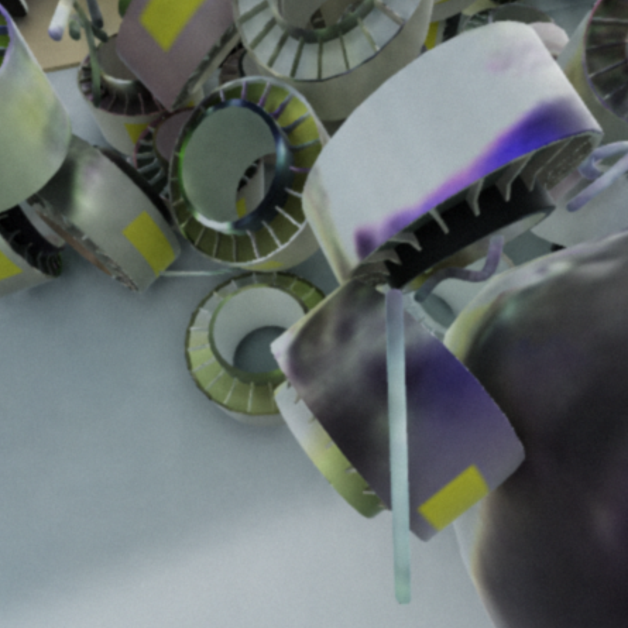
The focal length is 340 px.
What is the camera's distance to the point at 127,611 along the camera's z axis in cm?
12.3

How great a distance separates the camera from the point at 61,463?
0.460 feet

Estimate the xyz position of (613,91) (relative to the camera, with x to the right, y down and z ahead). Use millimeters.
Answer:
(108, -80, 140)

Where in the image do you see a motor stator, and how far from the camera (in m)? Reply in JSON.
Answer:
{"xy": [491, 164], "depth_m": 0.068}

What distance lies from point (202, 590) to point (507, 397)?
142 mm

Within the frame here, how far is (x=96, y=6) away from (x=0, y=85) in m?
0.084

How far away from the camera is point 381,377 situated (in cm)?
6.6

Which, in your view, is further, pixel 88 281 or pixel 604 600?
pixel 88 281

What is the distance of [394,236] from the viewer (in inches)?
3.14

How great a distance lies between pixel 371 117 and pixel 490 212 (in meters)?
0.033

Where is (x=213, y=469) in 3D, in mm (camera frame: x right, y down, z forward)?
(-47, 73, 147)

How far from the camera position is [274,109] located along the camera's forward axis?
0.126m

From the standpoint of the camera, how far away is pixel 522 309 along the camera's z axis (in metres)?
0.086

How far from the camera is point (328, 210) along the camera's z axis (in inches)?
3.50

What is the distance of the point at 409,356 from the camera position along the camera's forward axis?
0.219 feet

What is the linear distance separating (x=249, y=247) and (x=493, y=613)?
0.440ft

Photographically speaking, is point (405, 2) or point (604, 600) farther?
point (405, 2)
